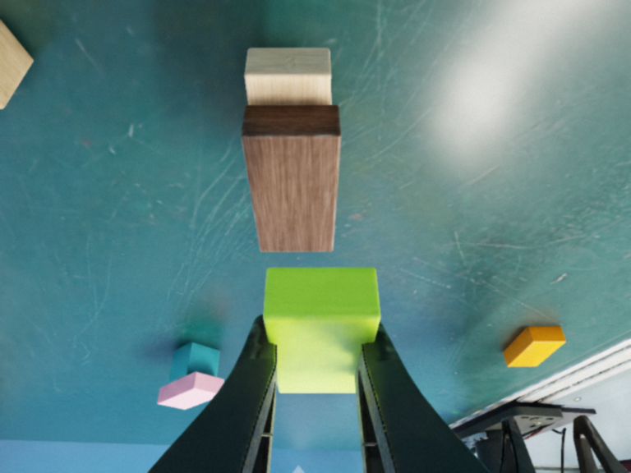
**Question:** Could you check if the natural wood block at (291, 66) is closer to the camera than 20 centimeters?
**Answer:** yes

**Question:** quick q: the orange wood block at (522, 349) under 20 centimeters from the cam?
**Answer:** no

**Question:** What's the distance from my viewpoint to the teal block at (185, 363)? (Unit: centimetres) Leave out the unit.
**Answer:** 37.6

